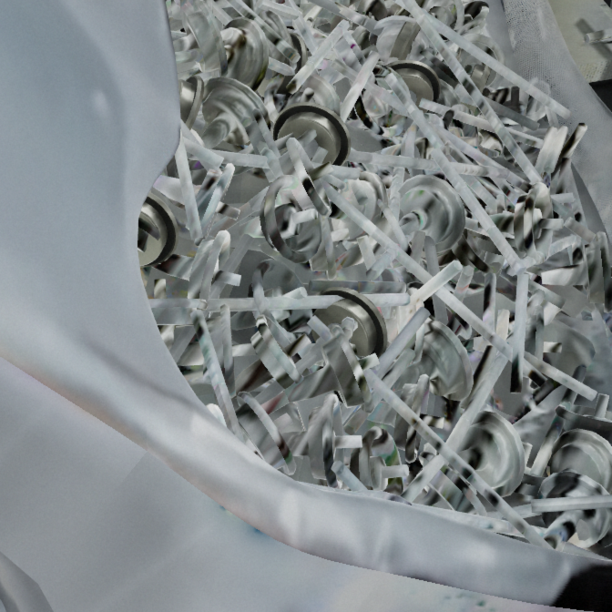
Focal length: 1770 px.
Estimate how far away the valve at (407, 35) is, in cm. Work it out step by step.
Real size ≈ 1.7 cm
Edge pixels: (397, 58), (413, 22)
Size in pixels = sqrt((413 - 397)^2 + (58 - 22)^2) = 39 px
Depth = focal length * real size / size in pixels = 1770 * 1.7 / 39 = 77.2 cm
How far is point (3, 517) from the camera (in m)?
0.39
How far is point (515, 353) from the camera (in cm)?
65.1
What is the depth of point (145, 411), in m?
0.40
